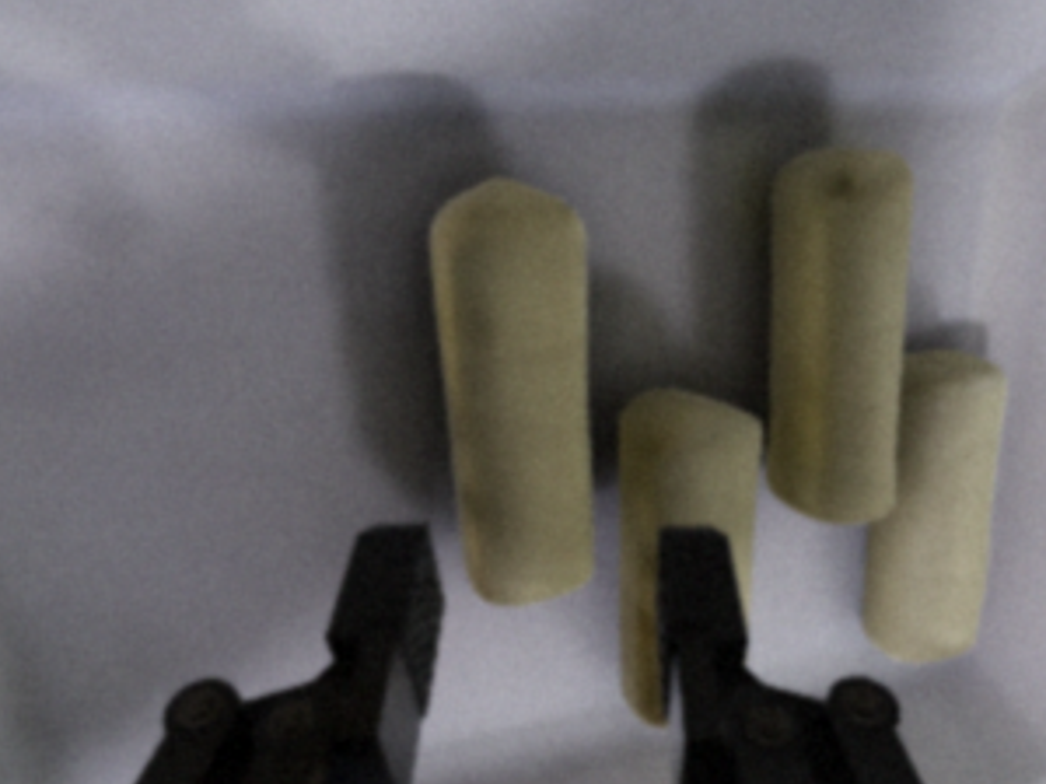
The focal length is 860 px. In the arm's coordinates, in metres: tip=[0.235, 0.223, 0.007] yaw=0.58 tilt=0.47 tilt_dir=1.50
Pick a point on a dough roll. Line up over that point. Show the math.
Dough roll: at (512, 327)
Spot straight below the gripper: (511, 491)
Error right in the image ≈ 0.001 m
Error up in the image ≈ 0.027 m
Image right, in the arm's axes = (cos(yaw), sin(yaw)) = (cos(0.58), sin(0.58)) = (0.836, 0.548)
Image up, in the arm's axes = (-sin(yaw), cos(yaw)) = (-0.548, 0.836)
Move = error right * image right + error up * image up = 0.001 * (0.836, 0.548) + 0.027 * (-0.548, 0.836) = (-0.014, 0.023) m
Target = tip + move = (0.235, 0.223) + (-0.014, 0.023) = (0.221, 0.246) m
Length of the move = sqrt((-0.014)^2 + 0.023^2) = 0.027 m
Lined up to begin with (within 0.02 m)? 0.027 >= 0.02, so no
